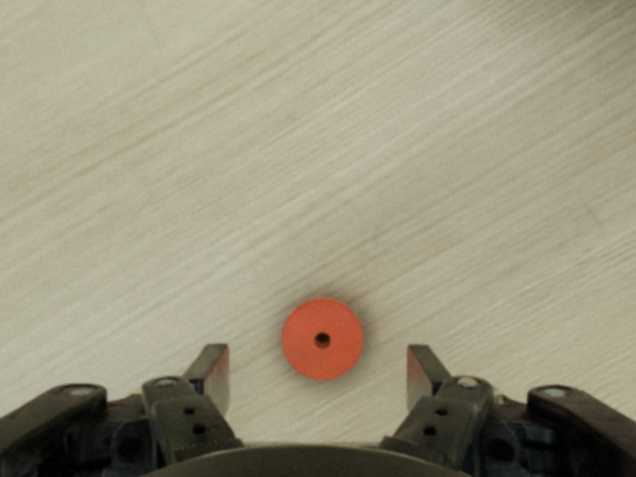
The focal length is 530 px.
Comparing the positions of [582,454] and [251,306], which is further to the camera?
[251,306]

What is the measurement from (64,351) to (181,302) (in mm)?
60

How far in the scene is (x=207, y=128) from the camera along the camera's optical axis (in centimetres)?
24.0

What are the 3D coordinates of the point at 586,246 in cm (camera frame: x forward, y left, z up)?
(24.1, -12.2, -0.4)

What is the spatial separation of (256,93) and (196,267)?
8.4 cm

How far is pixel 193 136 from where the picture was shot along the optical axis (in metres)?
0.241

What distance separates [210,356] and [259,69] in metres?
0.136

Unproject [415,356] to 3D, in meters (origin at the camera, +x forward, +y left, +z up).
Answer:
(0.159, -0.029, -0.035)

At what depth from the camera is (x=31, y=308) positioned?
248 millimetres

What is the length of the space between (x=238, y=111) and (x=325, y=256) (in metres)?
0.076

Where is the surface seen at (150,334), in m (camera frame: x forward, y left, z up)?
(0.247, 0.078, -0.045)

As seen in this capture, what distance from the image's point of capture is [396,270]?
243 mm

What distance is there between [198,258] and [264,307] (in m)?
0.037

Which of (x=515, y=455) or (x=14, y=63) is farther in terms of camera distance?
(x=14, y=63)

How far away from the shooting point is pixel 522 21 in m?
0.234

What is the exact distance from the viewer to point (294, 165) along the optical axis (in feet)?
0.790

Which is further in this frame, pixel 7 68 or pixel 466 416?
pixel 7 68

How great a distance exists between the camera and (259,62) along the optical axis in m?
0.238

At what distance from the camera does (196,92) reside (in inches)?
9.42

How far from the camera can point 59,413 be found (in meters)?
0.110

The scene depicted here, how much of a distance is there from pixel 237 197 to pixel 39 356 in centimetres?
12.0
